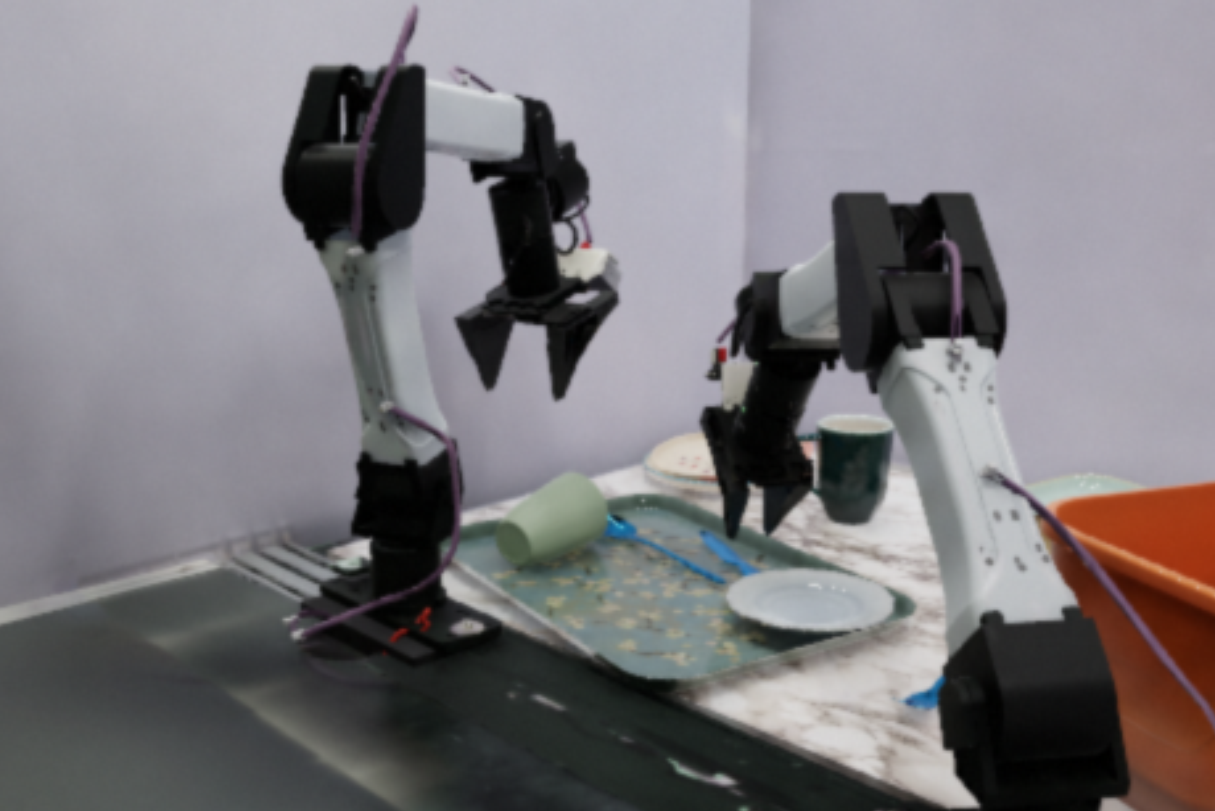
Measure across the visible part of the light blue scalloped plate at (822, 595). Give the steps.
Physical size ≈ 14.6 cm
Opposite edges: (729, 602), (892, 602)
Apparent size = 892 - 729 = 163 px
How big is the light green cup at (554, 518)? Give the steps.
Physical size ≈ 12.0 cm
Opposite edges: (499, 546), (602, 495)
Apparent size = sqrt((602 - 499)^2 + (546 - 495)^2) = 115 px
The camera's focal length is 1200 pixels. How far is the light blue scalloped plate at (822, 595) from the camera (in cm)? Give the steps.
Depth = focal length * physical size / apparent size = 1200 * 14.6 / 163 = 107.5 cm
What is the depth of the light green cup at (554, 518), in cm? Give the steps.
Depth = focal length * physical size / apparent size = 1200 * 12.0 / 115 = 125.2 cm
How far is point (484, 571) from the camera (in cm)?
120.5
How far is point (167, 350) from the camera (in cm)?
118.0
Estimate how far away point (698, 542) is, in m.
1.291
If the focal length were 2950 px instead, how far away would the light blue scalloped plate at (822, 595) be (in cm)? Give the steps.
Depth = focal length * physical size / apparent size = 2950 * 14.6 / 163 = 264.2 cm
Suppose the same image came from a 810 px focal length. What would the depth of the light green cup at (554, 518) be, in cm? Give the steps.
Depth = focal length * physical size / apparent size = 810 * 12.0 / 115 = 84.5 cm
